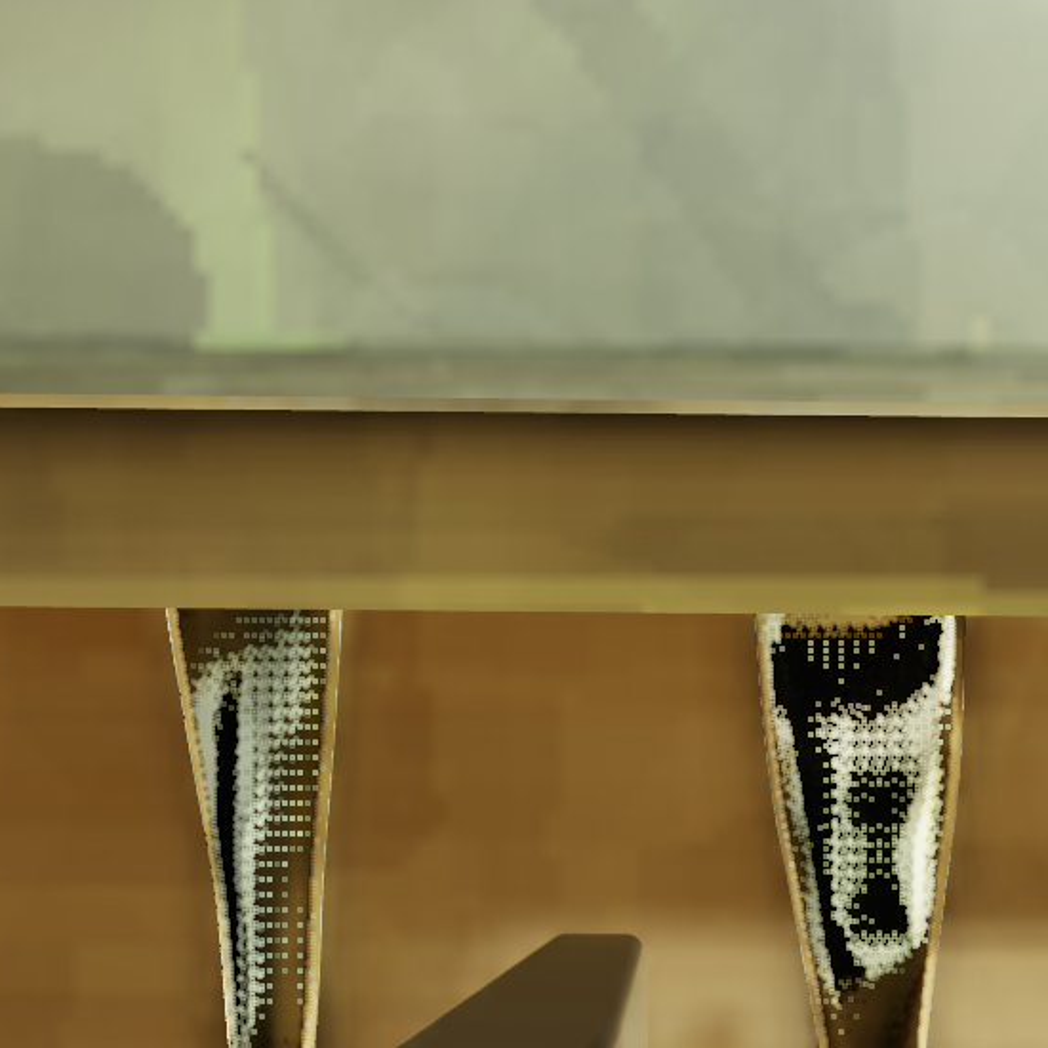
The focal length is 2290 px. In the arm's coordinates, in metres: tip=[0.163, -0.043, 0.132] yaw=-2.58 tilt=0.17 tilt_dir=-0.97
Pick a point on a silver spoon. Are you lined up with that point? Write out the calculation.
Silver spoon: at (233, 702)
Going straight down, the gripper lands at: (920, 596)
Gap right in the picture ≈ -0.075 m
Gap up in the picture ≈ -0.013 m
Picture right, in the arm's axes = (cos(yaw), sin(yaw)) = (cos(-2.58), sin(-2.58)) = (-0.846, -0.533)
Picture up, in the arm's axes = (-sin(yaw), cos(yaw)) = (0.533, -0.846)
Move = gap right × picture right + gap up × picture up = -0.075 × (-0.846, -0.533) + (-0.013) × (0.533, -0.846) = (0.057, 0.051) m
New position = tip + move = (0.163, -0.043) + (0.057, 0.051) = (0.220, 0.008) m
Distance to move = √(0.057² + 0.051²) = 0.076 m
Lined up (within 0.02 m)? 0.076 ≥ 0.02, so no
